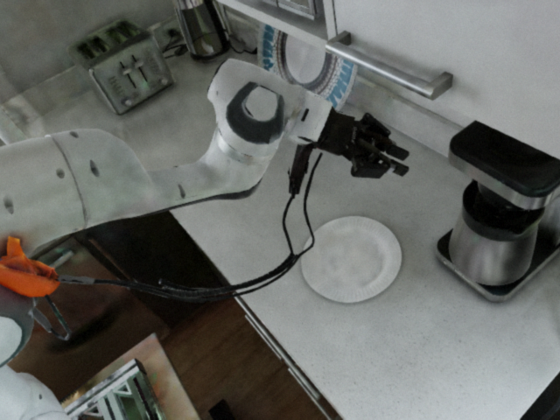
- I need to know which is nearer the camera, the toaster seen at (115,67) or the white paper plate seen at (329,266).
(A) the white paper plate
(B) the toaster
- (A) the white paper plate
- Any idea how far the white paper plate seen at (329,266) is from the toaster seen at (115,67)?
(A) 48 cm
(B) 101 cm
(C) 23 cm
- (B) 101 cm
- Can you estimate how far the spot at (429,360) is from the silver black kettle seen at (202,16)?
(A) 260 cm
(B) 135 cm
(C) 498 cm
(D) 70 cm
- (B) 135 cm
